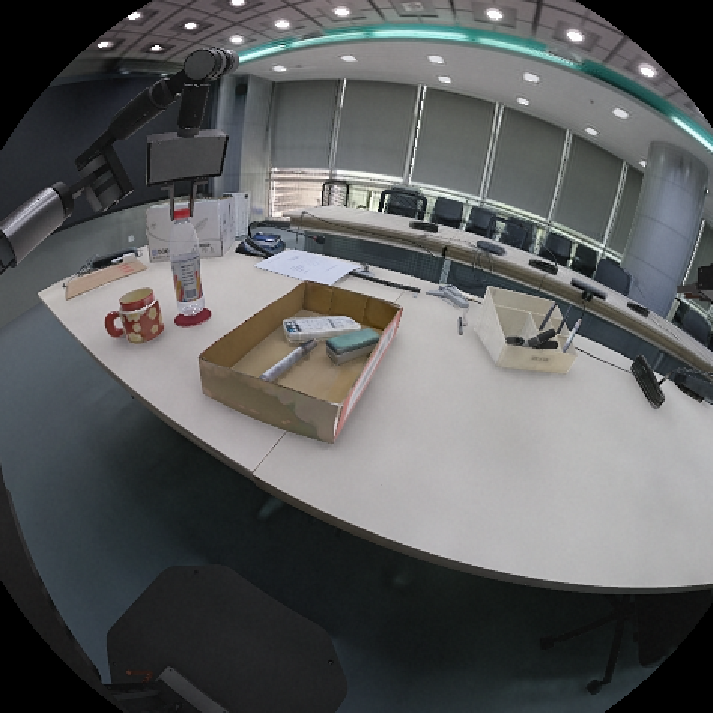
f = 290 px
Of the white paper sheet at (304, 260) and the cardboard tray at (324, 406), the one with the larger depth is the white paper sheet.
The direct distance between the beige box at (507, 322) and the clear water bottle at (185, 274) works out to 71cm.
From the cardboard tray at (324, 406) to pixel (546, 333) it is 48cm.
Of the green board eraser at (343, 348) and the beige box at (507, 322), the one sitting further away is the beige box.
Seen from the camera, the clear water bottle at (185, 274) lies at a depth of 50cm.
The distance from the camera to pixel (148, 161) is 31cm.
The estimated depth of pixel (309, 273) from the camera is 86cm.
